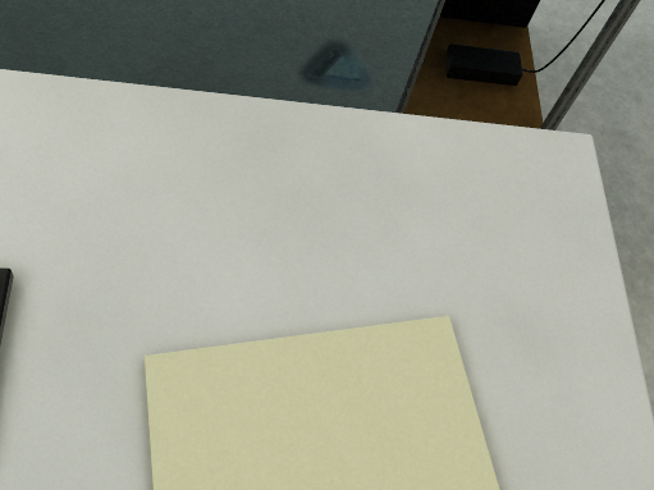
From the lens, pixel column 369, row 9 is about 85 centimeters away.
From the lens, pixel column 76, row 285 is about 52 centimeters away.
From the lens, pixel column 357, row 174 is about 60 centimeters away.
From the lens, pixel column 570, row 134 is about 65 centimeters away.
From the lens, pixel column 467, row 131 is about 64 centimeters away.
From the lens, pixel column 193, row 138 is about 59 centimeters away.
The camera sees pixel column 392, row 37 at a depth of 89 centimeters.
Between pixel column 369, row 9 and pixel column 467, row 131, the distance is 28 centimeters.
